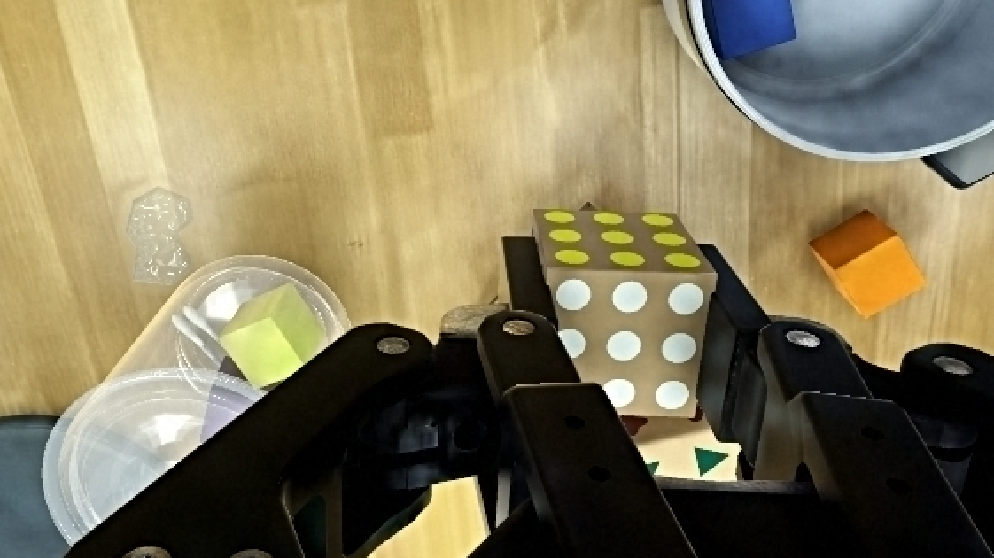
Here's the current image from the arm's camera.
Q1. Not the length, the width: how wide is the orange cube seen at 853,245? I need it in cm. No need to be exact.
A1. 3

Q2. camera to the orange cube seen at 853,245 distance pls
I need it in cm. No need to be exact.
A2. 31

